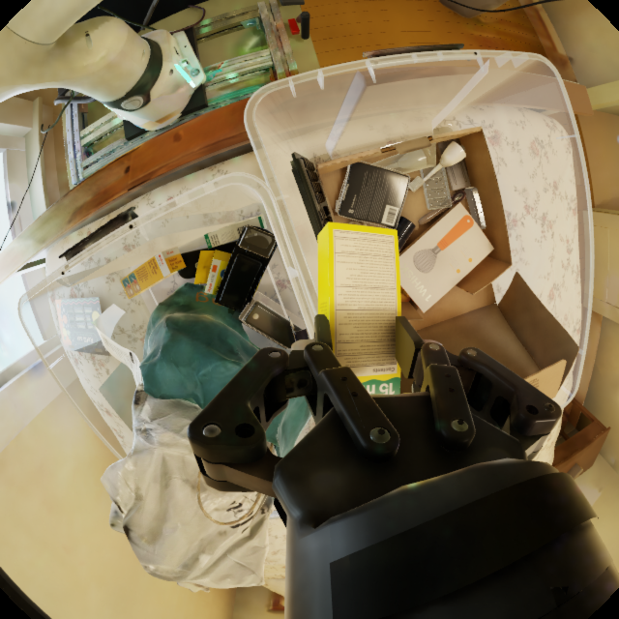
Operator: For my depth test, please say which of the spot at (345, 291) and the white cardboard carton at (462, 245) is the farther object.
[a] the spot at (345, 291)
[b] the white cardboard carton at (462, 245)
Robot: b
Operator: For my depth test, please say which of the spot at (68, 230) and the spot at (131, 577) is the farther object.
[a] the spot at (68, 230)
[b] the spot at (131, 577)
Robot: b
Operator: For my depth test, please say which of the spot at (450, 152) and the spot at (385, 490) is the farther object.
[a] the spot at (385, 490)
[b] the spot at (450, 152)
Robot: b
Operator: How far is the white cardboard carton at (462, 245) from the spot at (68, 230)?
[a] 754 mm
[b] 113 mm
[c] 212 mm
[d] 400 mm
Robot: a
